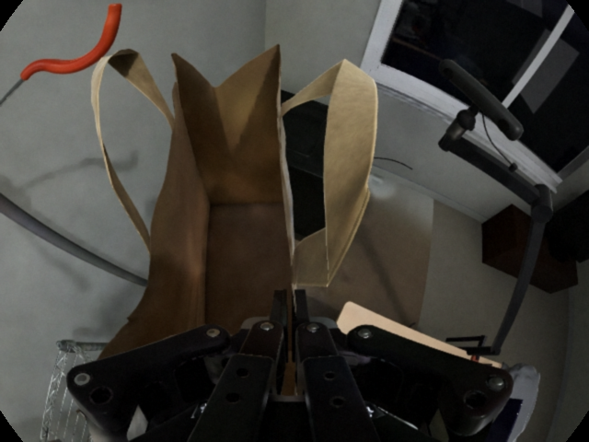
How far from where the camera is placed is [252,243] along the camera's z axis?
1.535 feet

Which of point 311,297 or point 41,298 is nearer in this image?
point 41,298

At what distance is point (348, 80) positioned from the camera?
9.4cm

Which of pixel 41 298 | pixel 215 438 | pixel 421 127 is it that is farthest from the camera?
pixel 421 127

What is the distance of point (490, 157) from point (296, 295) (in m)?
0.430

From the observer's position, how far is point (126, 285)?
2.648 ft

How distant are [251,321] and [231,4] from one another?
1.175 metres

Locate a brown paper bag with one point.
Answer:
(214, 218)

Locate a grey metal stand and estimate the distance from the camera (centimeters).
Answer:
(71,249), 35.9 centimeters

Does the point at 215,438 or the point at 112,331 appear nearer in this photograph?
the point at 215,438

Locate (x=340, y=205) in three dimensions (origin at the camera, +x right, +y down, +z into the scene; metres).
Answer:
(0.013, -0.004, 0.066)

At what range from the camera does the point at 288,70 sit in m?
1.330

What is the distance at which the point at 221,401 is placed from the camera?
0.040 metres

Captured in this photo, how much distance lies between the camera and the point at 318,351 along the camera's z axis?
6.6cm

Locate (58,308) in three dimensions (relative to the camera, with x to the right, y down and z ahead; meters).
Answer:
(-0.719, 0.265, 0.447)

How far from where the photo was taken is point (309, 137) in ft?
3.504

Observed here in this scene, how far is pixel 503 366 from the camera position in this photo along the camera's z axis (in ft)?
1.990

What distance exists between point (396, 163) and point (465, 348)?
1.402 metres

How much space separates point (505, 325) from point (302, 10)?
63.08 inches
